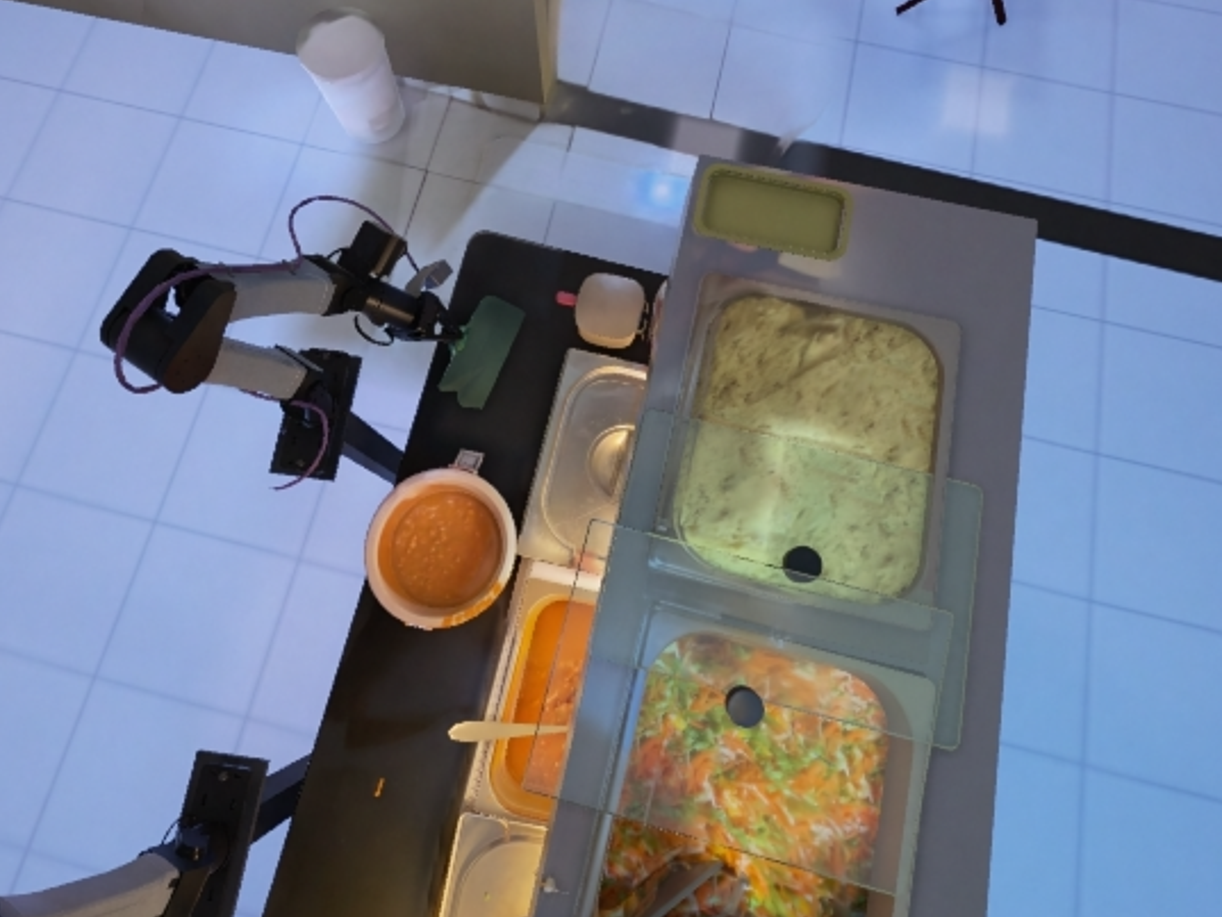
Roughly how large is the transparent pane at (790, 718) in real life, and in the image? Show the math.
Physical size ≈ 33.9 cm
Edges: (555, 657), (928, 755)
Size in pixels = sqrt((928 - 555)^2 + (755 - 657)^2) = 386 px
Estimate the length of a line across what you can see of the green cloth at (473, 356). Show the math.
Physical size ≈ 17.9 cm
Edges: (457, 394), (500, 299)
Size in pixels = sqrt((500 - 457)^2 + (394 - 299)^2) = 104 px
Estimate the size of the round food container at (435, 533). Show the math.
Physical size ≈ 22.2 cm
Edges: (369, 583), (509, 513)
Size in pixels = sqrt((509 - 369)^2 + (583 - 513)^2) = 157 px
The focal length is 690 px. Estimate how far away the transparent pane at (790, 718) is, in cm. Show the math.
Depth = focal length * physical size / size in pixels = 690 * 33.9 / 386 = 60.6 cm
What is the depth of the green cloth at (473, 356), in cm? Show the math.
Depth = focal length * physical size / size in pixels = 690 * 17.9 / 104 = 118.8 cm
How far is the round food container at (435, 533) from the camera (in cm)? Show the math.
Depth = focal length * physical size / size in pixels = 690 * 22.2 / 157 = 97.6 cm
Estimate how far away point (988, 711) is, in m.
0.63
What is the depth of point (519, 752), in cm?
106.6
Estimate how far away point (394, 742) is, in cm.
100.4
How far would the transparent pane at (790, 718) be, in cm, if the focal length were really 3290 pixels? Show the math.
Depth = focal length * physical size / size in pixels = 3290 * 33.9 / 386 = 288.9 cm
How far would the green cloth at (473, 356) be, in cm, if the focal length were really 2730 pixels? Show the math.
Depth = focal length * physical size / size in pixels = 2730 * 17.9 / 104 = 469.9 cm
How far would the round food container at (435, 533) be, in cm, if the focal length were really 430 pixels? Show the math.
Depth = focal length * physical size / size in pixels = 430 * 22.2 / 157 = 60.8 cm
